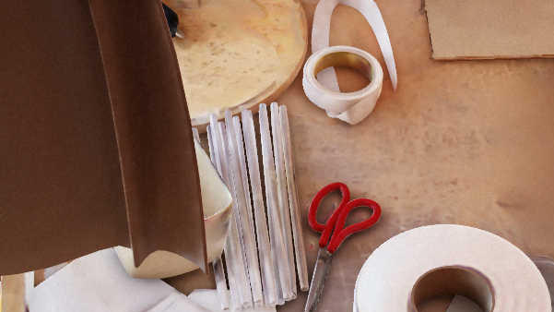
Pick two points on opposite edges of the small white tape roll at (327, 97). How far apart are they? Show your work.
Physical size ≈ 11.6 cm
Edge pixels: (306, 62), (394, 62)
Size in the image = 394 - 306 = 88 px
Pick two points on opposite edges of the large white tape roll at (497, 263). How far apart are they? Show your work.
Physical size ≈ 21.1 cm
Edge pixels: (353, 311), (551, 311)
Size in the image = 551 - 353 = 198 px
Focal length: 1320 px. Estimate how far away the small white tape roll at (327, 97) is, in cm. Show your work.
Distance from the camera = focal length × physical size / size in the image = 1320 × 11.6 / 88 = 174.0 cm
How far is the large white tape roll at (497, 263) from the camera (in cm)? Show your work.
Distance from the camera = focal length × physical size / size in the image = 1320 × 21.1 / 198 = 140.7 cm
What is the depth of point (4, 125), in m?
0.959
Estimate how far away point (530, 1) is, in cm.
181.4
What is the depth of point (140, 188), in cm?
102.5
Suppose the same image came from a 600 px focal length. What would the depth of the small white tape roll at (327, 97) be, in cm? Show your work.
Distance from the camera = focal length × physical size / size in the image = 600 × 11.6 / 88 = 79.1 cm
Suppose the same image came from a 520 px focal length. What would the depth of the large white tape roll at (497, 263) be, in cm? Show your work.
Distance from the camera = focal length × physical size / size in the image = 520 × 21.1 / 198 = 55.4 cm
